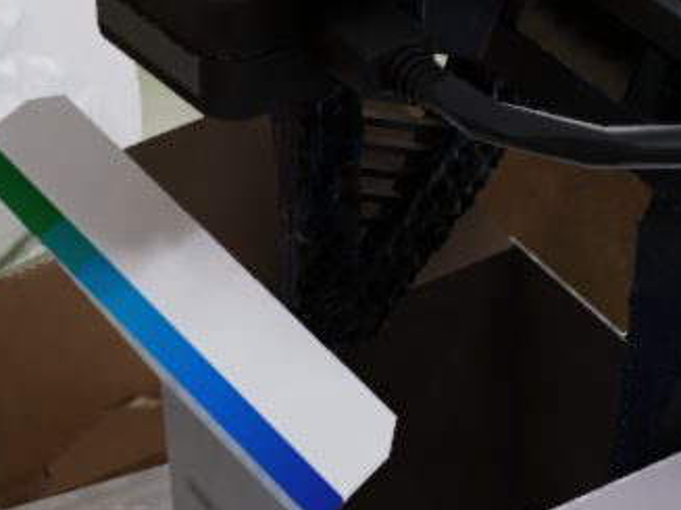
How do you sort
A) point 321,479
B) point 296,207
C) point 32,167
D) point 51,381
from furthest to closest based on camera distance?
point 51,381 → point 296,207 → point 32,167 → point 321,479

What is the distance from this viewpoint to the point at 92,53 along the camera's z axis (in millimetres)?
1883

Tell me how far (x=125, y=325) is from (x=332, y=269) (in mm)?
94

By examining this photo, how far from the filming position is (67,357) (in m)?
1.422

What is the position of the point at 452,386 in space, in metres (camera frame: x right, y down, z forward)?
(0.021, 0.025, 0.828)

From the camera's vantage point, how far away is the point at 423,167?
0.790 metres

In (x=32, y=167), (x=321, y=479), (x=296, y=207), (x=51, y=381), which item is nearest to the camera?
(x=321, y=479)

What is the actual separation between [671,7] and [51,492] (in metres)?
0.757

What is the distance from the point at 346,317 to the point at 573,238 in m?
0.596

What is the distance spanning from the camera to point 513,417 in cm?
84.1

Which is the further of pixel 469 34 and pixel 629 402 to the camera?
pixel 469 34

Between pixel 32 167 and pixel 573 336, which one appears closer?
pixel 32 167

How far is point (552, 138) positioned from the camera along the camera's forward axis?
64.6 cm

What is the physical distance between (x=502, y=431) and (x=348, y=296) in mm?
65

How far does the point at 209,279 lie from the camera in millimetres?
696

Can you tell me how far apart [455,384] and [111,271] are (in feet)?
0.449

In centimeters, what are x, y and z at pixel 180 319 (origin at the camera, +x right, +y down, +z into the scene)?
(-2.5, 1.0, 69.3)

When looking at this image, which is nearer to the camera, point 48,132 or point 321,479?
point 321,479

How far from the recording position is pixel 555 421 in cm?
82.8

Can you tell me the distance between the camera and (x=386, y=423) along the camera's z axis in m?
0.661

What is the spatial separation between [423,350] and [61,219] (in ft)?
0.394

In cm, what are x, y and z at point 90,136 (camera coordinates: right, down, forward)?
(-4.1, -2.0, 72.8)

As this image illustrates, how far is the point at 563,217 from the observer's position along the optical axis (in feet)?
4.559
